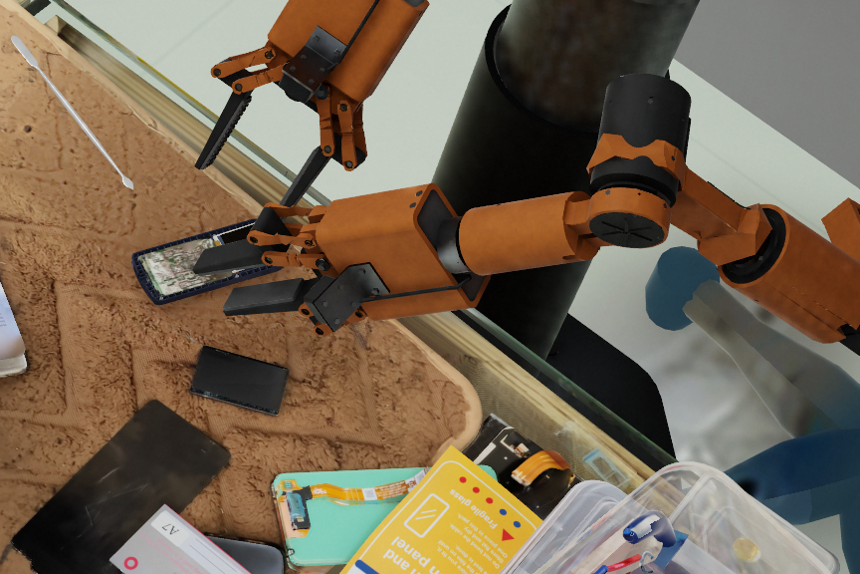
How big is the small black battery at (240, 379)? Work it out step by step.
Real span ≈ 6.7 cm
Opposite edges: (196, 367), (284, 392)
Apparent span = √((284 − 196)² + (392 − 367)²) = 91 px
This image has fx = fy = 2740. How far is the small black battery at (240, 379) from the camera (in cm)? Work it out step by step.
Depth = focal length × real span ÷ apparent span = 2740 × 6.7 ÷ 91 = 201.7 cm
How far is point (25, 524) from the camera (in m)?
1.891
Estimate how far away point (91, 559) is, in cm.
188.4
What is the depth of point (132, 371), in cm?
198.5
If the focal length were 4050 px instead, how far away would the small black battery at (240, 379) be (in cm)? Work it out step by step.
Depth = focal length × real span ÷ apparent span = 4050 × 6.7 ÷ 91 = 298.2 cm
